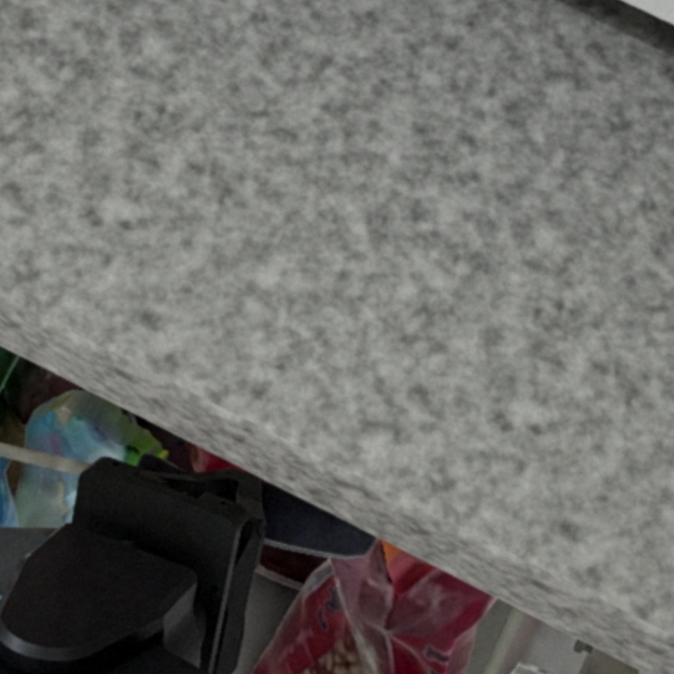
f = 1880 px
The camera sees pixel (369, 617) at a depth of 99.8 centimeters.
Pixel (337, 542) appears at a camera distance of 79.3 centimeters.
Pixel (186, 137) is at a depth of 45.2 centimeters.
